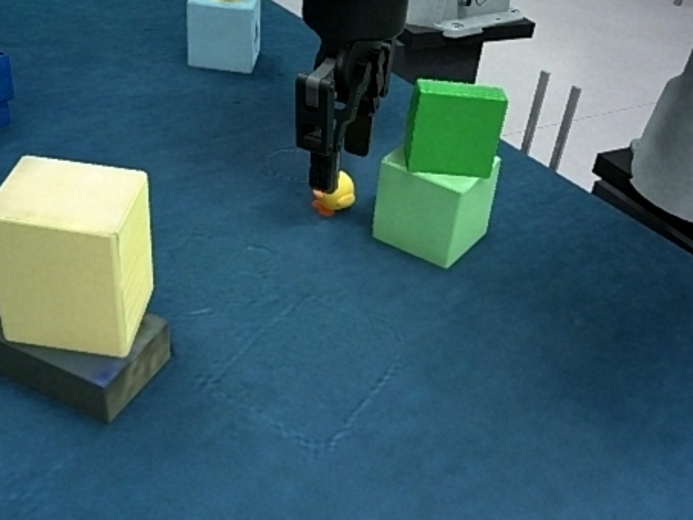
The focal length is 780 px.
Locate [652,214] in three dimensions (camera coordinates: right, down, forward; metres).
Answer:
(0.281, -0.041, 0.707)

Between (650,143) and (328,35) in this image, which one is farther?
(650,143)

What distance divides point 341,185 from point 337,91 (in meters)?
0.089

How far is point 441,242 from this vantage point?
58.5 centimetres

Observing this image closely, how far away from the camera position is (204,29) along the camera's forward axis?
2.749 feet

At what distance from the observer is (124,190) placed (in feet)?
1.393

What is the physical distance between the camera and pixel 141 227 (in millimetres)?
442

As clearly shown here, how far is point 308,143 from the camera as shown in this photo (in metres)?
0.559

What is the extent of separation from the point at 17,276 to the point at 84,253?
4.3 cm

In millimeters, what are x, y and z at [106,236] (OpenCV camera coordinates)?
(-119, -12, 392)

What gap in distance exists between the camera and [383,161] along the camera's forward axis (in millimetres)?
582

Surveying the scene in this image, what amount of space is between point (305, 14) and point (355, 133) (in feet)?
0.418

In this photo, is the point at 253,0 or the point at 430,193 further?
the point at 253,0

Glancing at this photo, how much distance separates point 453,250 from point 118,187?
0.864ft

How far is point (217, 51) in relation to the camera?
0.851 metres

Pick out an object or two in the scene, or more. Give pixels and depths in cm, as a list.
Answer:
- yellow cube (74, 243): 39.6 cm
- light green cube (452, 214): 56.9 cm
- green toy block (455, 133): 55.3 cm

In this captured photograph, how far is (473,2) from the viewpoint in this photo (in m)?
1.028

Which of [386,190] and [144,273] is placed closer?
[144,273]
